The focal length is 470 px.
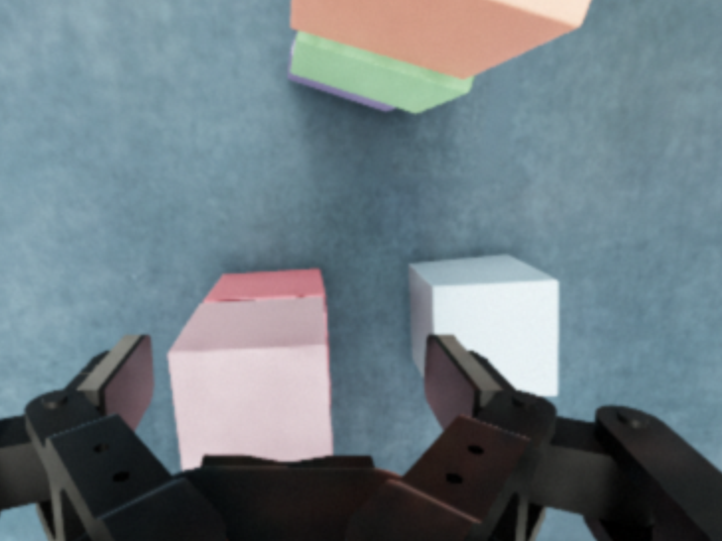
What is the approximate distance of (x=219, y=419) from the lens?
0.204 m

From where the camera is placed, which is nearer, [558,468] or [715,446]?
[558,468]

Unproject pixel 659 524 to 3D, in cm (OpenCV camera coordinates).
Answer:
(4.6, 4.0, 8.8)

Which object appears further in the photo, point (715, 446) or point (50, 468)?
point (715, 446)

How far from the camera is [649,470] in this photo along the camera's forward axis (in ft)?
0.300

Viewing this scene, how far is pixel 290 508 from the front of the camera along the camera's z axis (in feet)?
0.244

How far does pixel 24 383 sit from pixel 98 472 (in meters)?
0.340

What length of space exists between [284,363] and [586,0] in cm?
15.8

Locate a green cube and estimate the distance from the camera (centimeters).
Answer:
(318, 56), 18.5 centimeters

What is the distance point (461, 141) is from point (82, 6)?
26.6 centimetres

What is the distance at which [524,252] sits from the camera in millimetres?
353

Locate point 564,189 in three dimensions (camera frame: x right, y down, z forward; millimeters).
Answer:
(131, -57, 346)

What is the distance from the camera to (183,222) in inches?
12.28

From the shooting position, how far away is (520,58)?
31.9cm

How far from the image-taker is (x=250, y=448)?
8.24 inches

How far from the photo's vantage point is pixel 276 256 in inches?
12.90

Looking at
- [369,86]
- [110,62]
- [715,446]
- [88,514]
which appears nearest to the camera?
[88,514]

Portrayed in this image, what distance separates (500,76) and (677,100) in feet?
0.378
